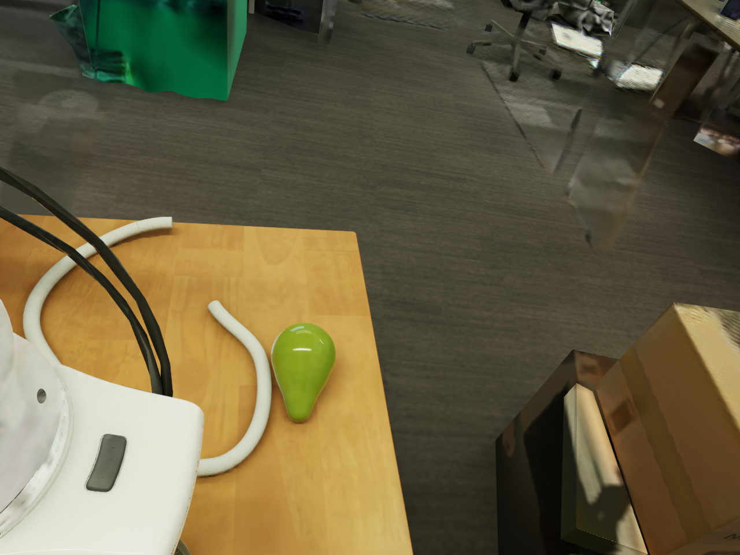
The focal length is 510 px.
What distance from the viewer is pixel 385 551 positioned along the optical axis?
42.8 centimetres

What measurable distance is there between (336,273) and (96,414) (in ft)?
1.452

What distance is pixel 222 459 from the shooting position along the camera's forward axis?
0.438 meters

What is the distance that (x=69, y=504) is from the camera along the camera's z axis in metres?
0.182

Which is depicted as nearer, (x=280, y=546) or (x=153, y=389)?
(x=153, y=389)

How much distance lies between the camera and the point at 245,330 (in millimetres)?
533

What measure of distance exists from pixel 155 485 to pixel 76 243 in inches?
18.92

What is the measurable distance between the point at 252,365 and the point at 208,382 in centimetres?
4.6

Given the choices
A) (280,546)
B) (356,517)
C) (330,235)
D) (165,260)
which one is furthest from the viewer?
(330,235)

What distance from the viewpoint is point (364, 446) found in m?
0.488

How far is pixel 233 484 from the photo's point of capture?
1.444ft

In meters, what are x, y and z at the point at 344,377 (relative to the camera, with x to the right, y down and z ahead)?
(-0.027, 0.106, 0.536)

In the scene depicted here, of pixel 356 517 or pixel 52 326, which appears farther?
pixel 52 326

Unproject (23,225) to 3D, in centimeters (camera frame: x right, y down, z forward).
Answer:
(-15.6, -2.4, 22.9)

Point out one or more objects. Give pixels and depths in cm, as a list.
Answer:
- green fruit (309, 368): 47.4 cm
- white rope (244, 445): 45.1 cm

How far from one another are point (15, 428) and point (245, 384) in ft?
1.147

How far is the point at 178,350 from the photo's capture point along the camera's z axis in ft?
1.698

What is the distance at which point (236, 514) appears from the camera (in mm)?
425
